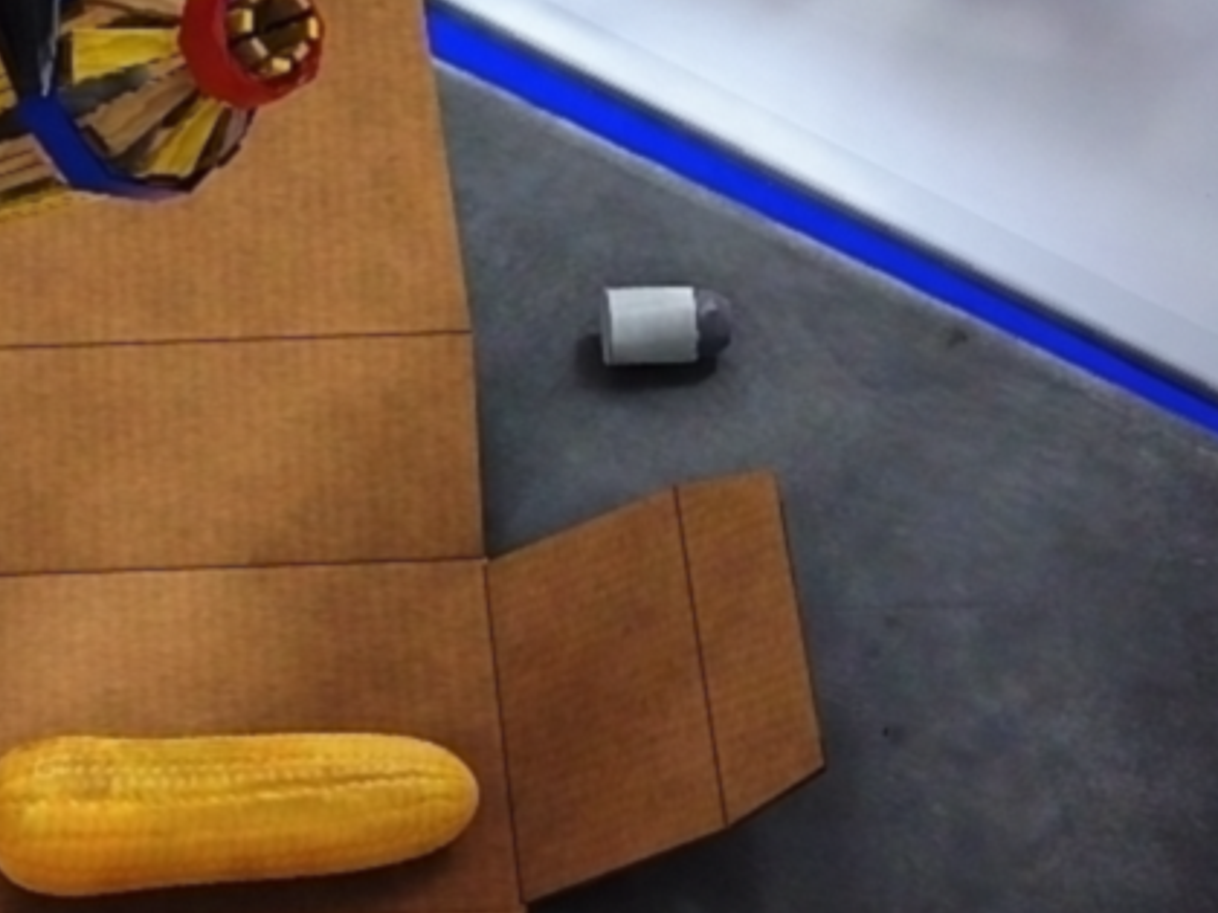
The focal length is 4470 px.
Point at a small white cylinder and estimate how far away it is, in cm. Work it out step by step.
Pixel: (680, 331)
Endpoints: (600, 326), (730, 326)
Span in the image = 730 - 600 = 130 px
True span ≈ 3.9 cm
Distance from the camera = focal length · true span / span in the image = 4470 · 3.9 / 130 = 134.1 cm
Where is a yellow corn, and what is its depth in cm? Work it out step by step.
Pixel: (140, 789)
Endpoints: (226, 736), (228, 881)
Span in the image = √((228 - 226)² + (881 - 736)²) = 145 px
True span ≈ 3.8 cm
Distance from the camera = focal length · true span / span in the image = 4470 · 3.8 / 145 = 117.1 cm
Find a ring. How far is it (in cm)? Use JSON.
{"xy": [207, 15], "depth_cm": 107.3}
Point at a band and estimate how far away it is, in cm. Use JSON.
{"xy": [56, 120], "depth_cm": 110.5}
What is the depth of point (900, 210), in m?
1.393
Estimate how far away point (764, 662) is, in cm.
121.1
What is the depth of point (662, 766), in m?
1.208
